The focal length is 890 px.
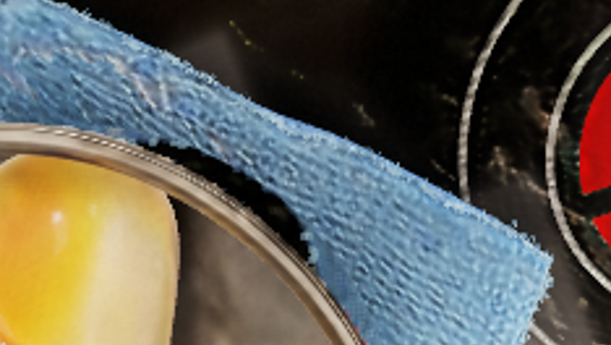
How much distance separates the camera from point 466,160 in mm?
157

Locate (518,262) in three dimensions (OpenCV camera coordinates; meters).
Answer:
(0.036, 0.015, 0.150)

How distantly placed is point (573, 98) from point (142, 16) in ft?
0.25

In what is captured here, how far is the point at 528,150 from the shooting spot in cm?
15.4

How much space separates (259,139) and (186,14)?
0.03 meters

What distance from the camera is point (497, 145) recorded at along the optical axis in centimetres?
15.5

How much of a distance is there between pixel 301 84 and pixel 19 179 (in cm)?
5.8

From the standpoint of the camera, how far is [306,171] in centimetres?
15.5

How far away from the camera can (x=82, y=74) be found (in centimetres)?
15.8

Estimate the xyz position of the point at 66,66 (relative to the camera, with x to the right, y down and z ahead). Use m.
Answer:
(-0.042, -0.019, 0.159)

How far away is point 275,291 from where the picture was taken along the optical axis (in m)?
0.14

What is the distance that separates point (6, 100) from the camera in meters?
0.16

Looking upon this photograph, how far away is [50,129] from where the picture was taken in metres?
0.11

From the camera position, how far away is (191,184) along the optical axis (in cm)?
10.5

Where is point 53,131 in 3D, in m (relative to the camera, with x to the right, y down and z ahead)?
(-0.029, -0.005, 0.106)
